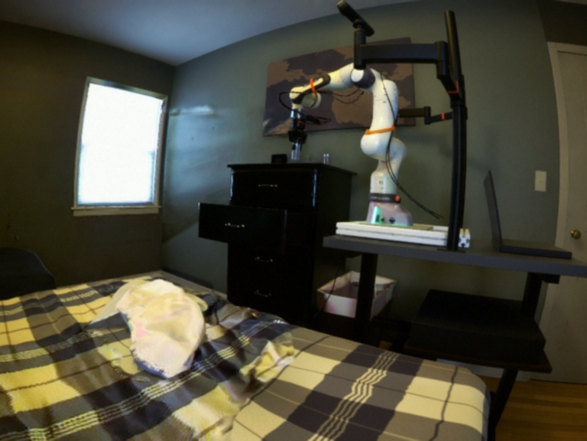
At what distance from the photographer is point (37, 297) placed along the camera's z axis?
2.671ft

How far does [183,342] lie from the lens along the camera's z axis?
0.66 m

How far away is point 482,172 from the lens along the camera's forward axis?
4.929 feet

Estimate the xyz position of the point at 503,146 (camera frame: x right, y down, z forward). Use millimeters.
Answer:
(1203, -423, 1421)

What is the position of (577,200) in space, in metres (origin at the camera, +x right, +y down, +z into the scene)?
(1.592, -0.114, 1.175)

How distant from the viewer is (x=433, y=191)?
1.67m

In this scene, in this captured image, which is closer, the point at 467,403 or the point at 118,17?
the point at 467,403

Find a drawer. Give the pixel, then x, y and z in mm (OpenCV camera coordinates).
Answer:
(271, 221), at (-100, 5, 1387)

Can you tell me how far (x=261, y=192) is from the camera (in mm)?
1737

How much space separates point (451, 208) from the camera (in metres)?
0.81

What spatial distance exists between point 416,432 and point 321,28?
7.996 ft

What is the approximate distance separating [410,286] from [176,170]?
2463 mm

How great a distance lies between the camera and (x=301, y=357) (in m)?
0.69

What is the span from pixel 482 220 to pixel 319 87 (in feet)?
3.81

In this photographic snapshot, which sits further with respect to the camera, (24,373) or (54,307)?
(54,307)

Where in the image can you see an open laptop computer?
(536, 249)

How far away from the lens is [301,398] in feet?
1.74

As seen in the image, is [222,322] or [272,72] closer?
[222,322]

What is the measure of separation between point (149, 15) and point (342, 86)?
5.973 feet
